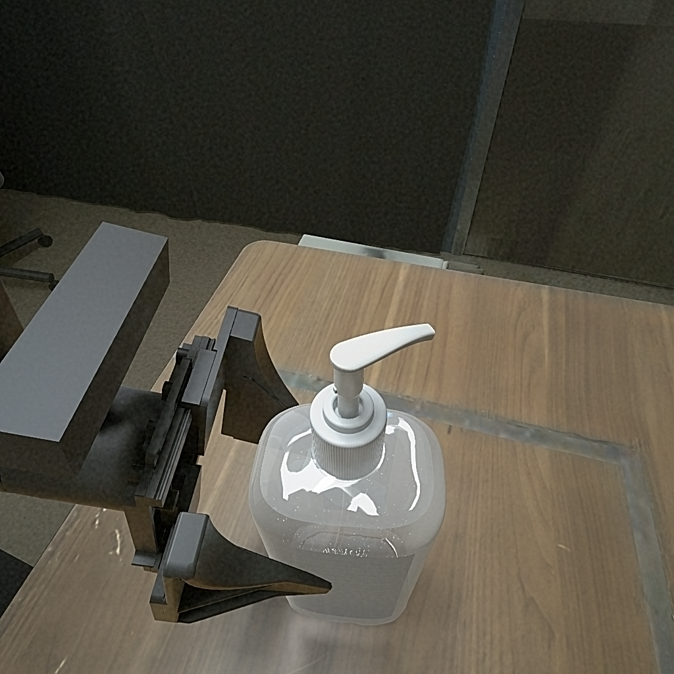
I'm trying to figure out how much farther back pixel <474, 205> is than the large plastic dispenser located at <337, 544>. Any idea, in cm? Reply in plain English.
The distance from the camera to pixel <474, 205> exceeds that to the large plastic dispenser located at <337, 544> by 159 cm.
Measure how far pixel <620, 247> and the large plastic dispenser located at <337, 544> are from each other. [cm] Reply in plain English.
The actual distance between pixel <620, 247> and the large plastic dispenser located at <337, 544> is close to 199 cm.
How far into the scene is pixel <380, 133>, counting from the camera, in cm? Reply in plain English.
Along the camera's viewing axis, pixel <380, 133> is 164 cm out.
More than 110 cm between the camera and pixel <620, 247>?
Yes
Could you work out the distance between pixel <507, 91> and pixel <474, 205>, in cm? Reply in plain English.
Taking depth into account, pixel <507, 91> and pixel <474, 205> are 42 cm apart.
